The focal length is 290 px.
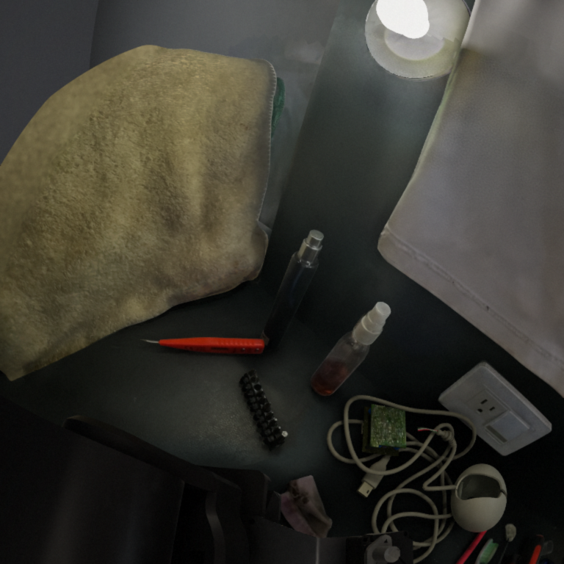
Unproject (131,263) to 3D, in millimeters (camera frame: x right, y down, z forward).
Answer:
(-161, -20, 277)

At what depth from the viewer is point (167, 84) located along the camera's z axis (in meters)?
0.188

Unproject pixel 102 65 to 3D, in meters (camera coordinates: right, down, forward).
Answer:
(-0.140, -0.169, 0.147)

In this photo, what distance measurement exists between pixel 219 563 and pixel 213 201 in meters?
0.299

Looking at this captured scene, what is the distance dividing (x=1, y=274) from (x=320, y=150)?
0.321m

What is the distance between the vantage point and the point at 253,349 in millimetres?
308

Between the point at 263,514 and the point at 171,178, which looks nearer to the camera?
the point at 263,514

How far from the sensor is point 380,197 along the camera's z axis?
0.787ft

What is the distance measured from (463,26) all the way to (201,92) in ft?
0.749

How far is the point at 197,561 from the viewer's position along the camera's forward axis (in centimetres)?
6.8

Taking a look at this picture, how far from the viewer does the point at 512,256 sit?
15.4 centimetres

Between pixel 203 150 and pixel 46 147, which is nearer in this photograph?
pixel 46 147

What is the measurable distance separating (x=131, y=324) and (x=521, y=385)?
41.6 cm

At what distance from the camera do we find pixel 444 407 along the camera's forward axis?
0.263m

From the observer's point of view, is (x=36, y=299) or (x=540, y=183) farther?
(x=36, y=299)

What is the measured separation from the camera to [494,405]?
210mm

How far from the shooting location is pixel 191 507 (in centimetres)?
8.3
